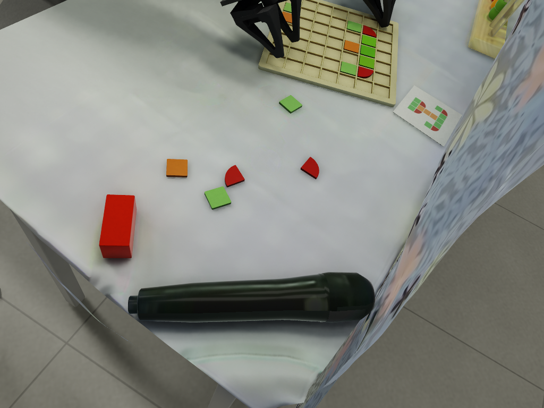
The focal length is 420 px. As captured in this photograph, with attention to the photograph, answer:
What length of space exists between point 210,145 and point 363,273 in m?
0.25

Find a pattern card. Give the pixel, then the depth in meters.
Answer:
(439, 113), 0.667 meters

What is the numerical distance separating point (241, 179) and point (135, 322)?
2.524 feet

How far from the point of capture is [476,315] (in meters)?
1.33

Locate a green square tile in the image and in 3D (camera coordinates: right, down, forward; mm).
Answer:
(290, 102), at (27, -147, 615)

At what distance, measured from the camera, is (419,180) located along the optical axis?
1.924ft

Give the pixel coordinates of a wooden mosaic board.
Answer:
[317, 36]

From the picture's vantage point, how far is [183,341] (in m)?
0.41

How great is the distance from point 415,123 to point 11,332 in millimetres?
1060

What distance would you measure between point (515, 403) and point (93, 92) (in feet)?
4.38

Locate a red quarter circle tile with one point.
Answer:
(310,167)

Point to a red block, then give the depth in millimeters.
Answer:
(121, 211), 442 millimeters

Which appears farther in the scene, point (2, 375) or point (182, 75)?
point (2, 375)

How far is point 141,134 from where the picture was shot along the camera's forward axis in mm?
539

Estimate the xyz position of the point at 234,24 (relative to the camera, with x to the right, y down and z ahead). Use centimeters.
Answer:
(-6.2, -29.5, 69.7)

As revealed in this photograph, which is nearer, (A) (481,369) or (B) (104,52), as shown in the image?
(B) (104,52)

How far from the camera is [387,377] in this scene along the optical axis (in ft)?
3.86

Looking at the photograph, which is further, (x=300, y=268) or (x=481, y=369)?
(x=481, y=369)

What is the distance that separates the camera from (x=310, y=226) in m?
0.51

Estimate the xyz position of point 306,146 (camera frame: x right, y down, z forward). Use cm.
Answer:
(4.7, -7.8, 58.1)

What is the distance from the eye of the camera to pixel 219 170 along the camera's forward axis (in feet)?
1.75

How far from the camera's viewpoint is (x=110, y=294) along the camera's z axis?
424mm
